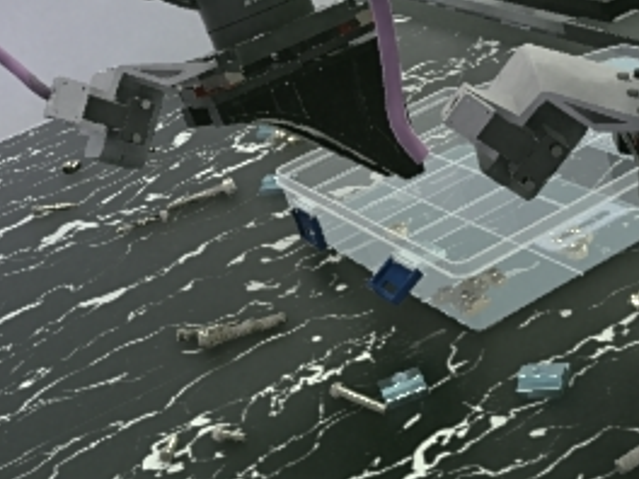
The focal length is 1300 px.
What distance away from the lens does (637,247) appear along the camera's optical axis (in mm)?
640

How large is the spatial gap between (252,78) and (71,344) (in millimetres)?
191

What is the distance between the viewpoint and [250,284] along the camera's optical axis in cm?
73.1

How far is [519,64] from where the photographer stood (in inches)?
20.14

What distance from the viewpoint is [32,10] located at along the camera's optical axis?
118.8cm

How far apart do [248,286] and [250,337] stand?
59mm

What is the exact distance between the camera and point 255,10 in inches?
25.67

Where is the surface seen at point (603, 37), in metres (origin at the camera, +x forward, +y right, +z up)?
(0.922, 0.204, 0.145)

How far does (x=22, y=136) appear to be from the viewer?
1106 mm

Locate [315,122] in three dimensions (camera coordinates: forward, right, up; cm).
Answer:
(66.9, -0.2, 6.0)

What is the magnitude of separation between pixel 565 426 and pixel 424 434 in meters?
0.06

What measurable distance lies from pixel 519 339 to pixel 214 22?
22.3 cm

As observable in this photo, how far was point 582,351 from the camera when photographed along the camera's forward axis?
57.3 centimetres

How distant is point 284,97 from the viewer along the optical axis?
661 millimetres

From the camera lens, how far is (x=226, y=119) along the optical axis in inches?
25.43

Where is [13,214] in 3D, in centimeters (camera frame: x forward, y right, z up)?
(94.4, -21.8, 1.8)

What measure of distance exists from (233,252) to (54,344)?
0.380ft

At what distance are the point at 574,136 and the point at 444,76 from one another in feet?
1.50
